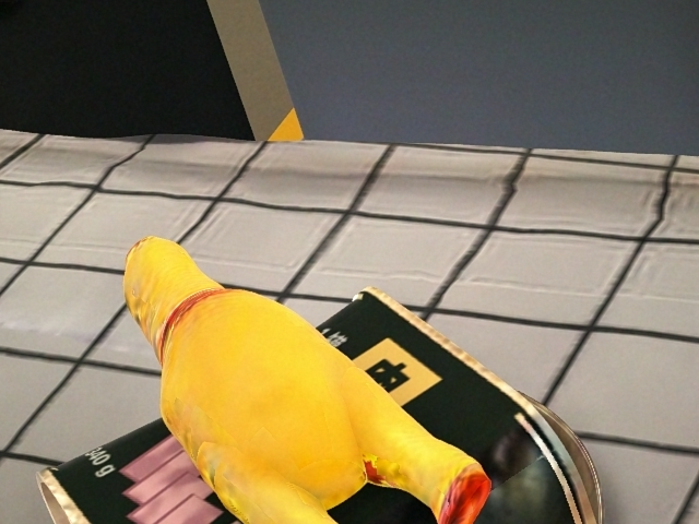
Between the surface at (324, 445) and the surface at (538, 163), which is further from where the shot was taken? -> the surface at (538, 163)
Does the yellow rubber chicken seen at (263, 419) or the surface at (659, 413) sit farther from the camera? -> The surface at (659, 413).
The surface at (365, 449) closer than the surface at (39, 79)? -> yes
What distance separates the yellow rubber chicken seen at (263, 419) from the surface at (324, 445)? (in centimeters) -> My estimate is 1.3 cm.
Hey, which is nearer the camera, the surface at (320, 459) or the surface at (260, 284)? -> The surface at (320, 459), by the look of it.
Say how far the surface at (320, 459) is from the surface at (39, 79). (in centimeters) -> That's roughly 44.7 cm.
